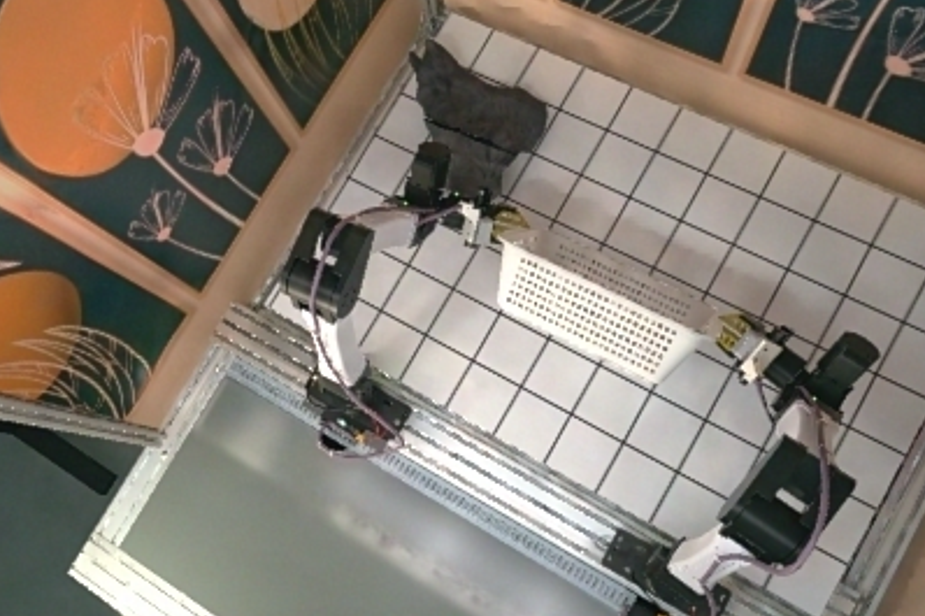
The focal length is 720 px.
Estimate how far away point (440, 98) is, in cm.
133.2
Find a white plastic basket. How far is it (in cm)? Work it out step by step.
Location: (672, 349)
Edge pixels: (502, 255), (692, 350)
Apparent size = sqrt((692 - 502)^2 + (350 - 255)^2) = 212 px
Actual size: about 30.5 cm
Depth = focal length * actual size / apparent size = 720 * 30.5 / 212 = 103.6 cm
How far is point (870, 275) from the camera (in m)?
1.210
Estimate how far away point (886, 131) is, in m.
1.147
